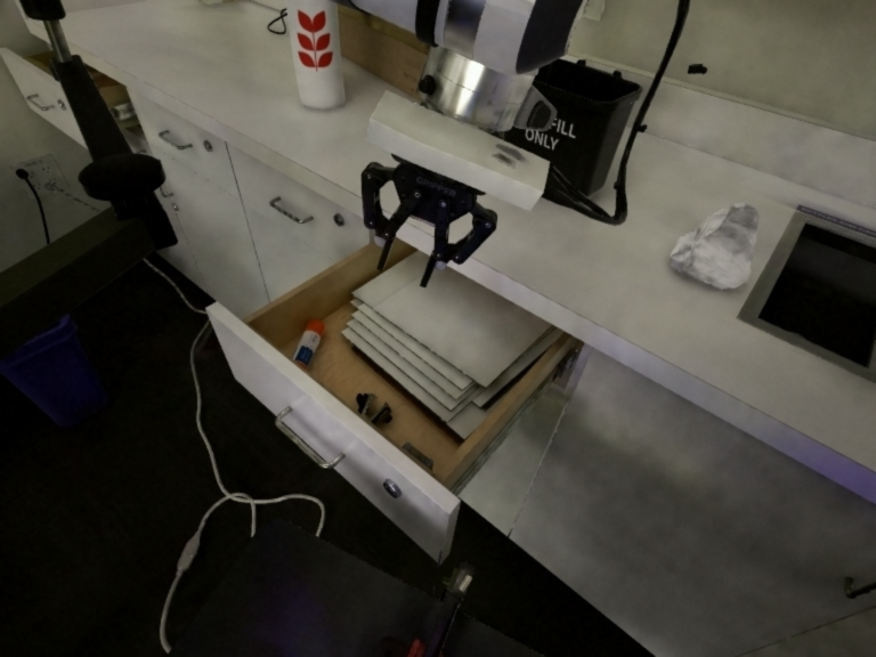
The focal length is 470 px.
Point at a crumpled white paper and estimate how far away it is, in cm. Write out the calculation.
Location: (710, 258)
Opposite edges: (704, 282), (727, 206)
Size in the image = sqrt((727 - 704)**2 + (282 - 206)**2) = 79 px
Physical size ~ 10.0 cm
Depth = focal length * physical size / size in the image = 470 * 10.0 / 79 = 59.5 cm
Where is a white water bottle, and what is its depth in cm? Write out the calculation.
Location: (309, 43)
Opposite edges: (293, 55), (339, 51)
Size in the image = sqrt((339 - 293)**2 + (55 - 51)**2) = 46 px
Physical size ~ 8.9 cm
Depth = focal length * physical size / size in the image = 470 * 8.9 / 46 = 90.9 cm
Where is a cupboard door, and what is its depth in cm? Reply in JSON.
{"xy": [232, 244], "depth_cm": 126.9}
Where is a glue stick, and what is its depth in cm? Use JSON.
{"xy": [301, 358], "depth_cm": 67.9}
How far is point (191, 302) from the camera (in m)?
1.78
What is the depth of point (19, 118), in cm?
139.0
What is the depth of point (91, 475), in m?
1.29
